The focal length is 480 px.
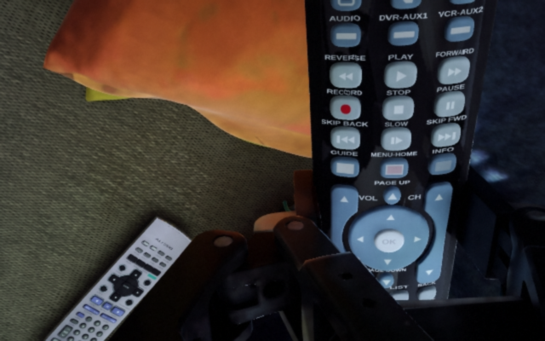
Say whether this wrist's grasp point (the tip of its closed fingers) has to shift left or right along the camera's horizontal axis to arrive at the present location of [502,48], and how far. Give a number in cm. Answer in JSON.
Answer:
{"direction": "right", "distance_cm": 5.7}

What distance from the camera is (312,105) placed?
138 millimetres

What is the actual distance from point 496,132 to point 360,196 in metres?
0.110

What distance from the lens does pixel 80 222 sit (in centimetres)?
46.4

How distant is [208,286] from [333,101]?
0.061 m

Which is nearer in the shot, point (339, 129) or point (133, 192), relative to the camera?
point (339, 129)

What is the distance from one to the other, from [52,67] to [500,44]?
0.958ft

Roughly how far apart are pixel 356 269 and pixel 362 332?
0.73 inches

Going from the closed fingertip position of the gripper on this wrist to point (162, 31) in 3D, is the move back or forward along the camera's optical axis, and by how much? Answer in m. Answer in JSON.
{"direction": "forward", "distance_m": 0.125}

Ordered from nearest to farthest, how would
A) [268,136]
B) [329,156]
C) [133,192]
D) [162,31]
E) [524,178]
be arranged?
[329,156]
[524,178]
[162,31]
[268,136]
[133,192]

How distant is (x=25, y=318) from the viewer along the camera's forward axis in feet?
1.560

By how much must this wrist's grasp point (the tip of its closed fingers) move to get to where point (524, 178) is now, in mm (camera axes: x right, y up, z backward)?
(82, 3, -59)

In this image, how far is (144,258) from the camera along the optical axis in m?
0.483

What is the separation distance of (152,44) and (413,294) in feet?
0.718

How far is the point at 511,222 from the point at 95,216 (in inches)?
16.45

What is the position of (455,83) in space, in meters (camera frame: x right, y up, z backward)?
(0.048, 0.023, -0.127)

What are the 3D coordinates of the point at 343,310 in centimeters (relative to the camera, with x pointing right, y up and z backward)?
(1.3, -2.5, -8.5)

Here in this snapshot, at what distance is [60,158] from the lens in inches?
17.26

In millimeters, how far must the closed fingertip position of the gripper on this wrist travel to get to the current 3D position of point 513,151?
93

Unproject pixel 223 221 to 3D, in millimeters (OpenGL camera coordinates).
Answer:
(-53, -55, -520)

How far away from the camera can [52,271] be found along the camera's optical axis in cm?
47.0

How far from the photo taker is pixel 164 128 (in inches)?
18.33

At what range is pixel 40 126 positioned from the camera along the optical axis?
1.391 ft

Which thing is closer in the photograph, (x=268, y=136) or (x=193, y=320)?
(x=193, y=320)

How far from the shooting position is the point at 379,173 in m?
0.142

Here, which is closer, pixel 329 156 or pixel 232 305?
pixel 232 305

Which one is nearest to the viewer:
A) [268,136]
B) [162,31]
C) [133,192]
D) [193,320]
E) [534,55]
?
[193,320]
